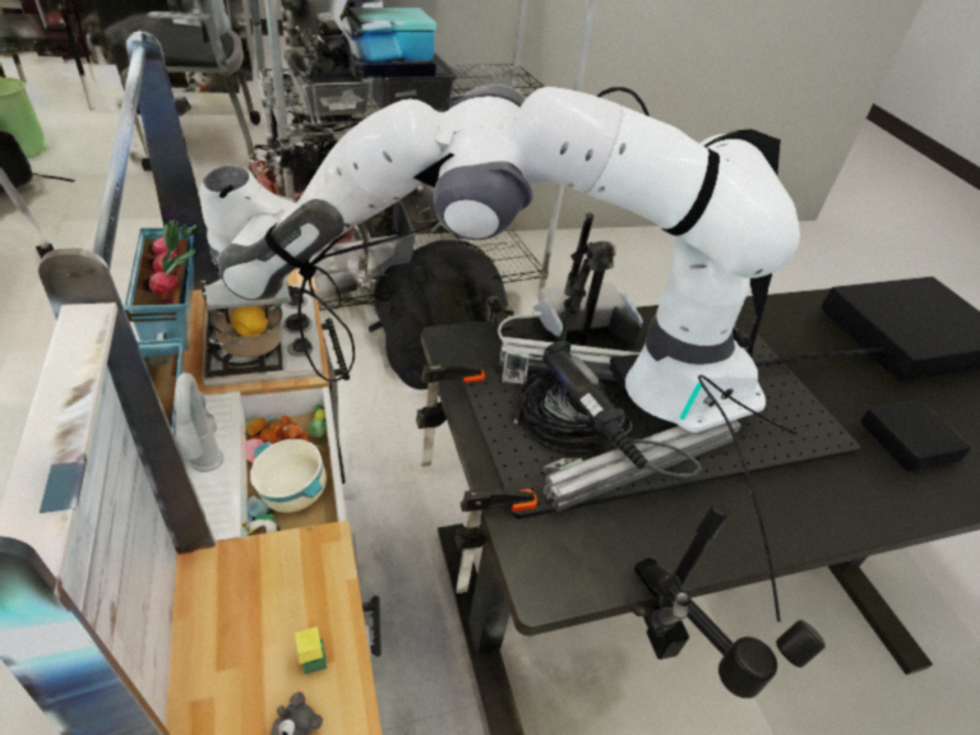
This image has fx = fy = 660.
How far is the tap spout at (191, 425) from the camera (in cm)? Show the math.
Actual size ≈ 12.5 cm
Edges: (190, 373), (193, 460)
Size in pixels = √((193 - 190)² + (460 - 373)²) = 87 px
Distance from the camera = focal length · actual size / size in pixels = 660 · 12.5 / 87 = 94.8 cm
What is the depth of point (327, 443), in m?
1.27
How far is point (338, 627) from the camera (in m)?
0.93
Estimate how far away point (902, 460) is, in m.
1.08
